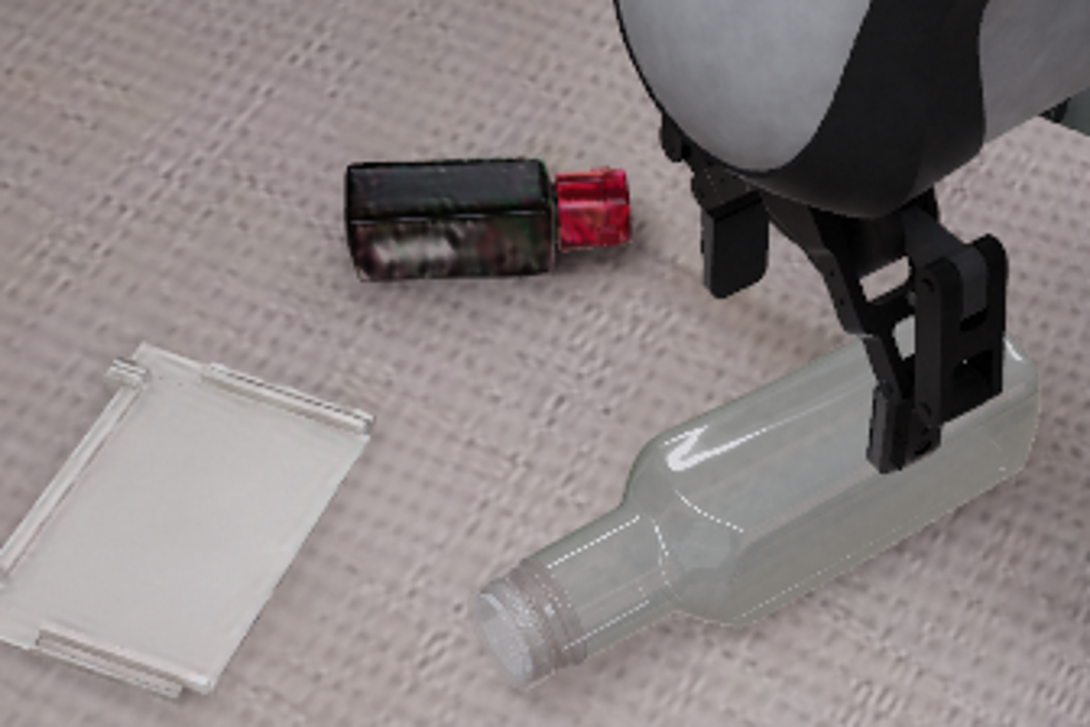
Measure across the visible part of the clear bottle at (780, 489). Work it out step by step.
Actual size: about 7.1 cm
Endpoints: (730, 399), (830, 580)
Size in pixels = sqrt((830 - 730)^2 + (580 - 399)^2) = 207 px
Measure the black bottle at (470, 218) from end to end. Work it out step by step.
Actual size: about 7.9 cm
Endpoints: (344, 225), (557, 214)
Size in pixels = sqrt((557 - 344)^2 + (225 - 214)^2) = 213 px
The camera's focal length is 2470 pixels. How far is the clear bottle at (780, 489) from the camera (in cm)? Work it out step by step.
Depth = focal length * actual size / size in pixels = 2470 * 7.1 / 207 = 84.7 cm
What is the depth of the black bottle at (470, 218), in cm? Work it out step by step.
Depth = focal length * actual size / size in pixels = 2470 * 7.9 / 213 = 91.6 cm
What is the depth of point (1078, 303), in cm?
95.2
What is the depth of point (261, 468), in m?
0.883
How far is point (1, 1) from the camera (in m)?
1.039
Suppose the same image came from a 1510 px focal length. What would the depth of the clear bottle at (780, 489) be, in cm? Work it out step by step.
Depth = focal length * actual size / size in pixels = 1510 * 7.1 / 207 = 51.8 cm
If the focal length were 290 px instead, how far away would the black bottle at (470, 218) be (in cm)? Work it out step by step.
Depth = focal length * actual size / size in pixels = 290 * 7.9 / 213 = 10.8 cm
